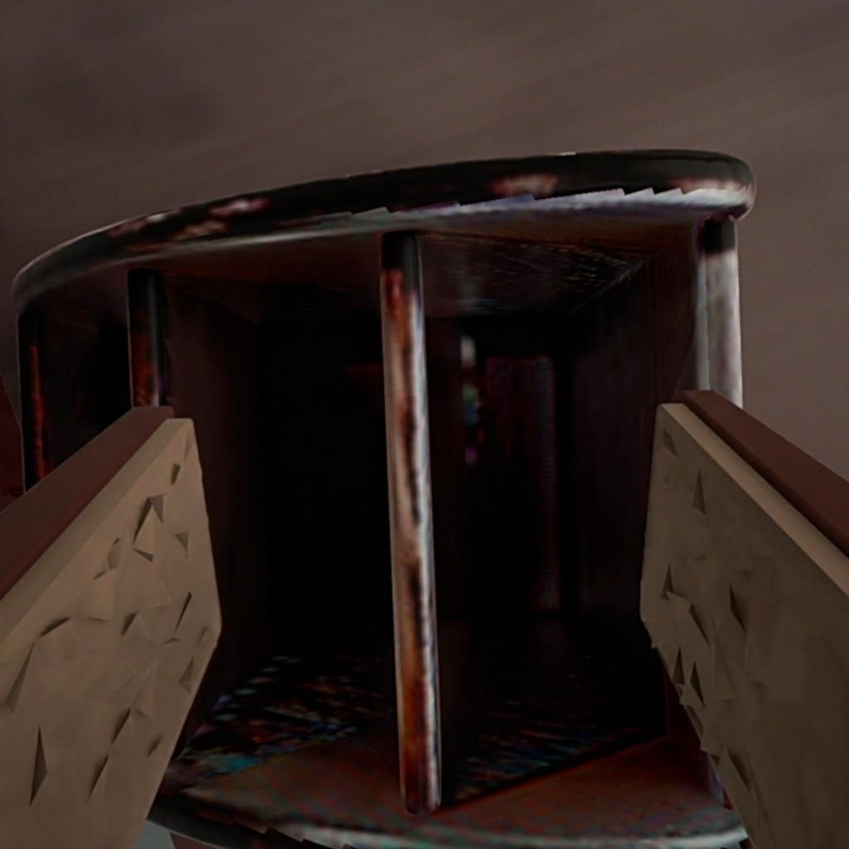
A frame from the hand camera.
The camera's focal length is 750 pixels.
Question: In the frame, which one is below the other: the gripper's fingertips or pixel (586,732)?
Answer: pixel (586,732)

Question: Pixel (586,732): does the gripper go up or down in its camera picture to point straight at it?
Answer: down

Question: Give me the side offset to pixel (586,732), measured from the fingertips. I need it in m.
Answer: 0.031 right

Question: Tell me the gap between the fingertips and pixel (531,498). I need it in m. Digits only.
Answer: 0.150

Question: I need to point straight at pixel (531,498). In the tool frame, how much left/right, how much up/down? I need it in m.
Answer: 0.033 right, 0.062 down

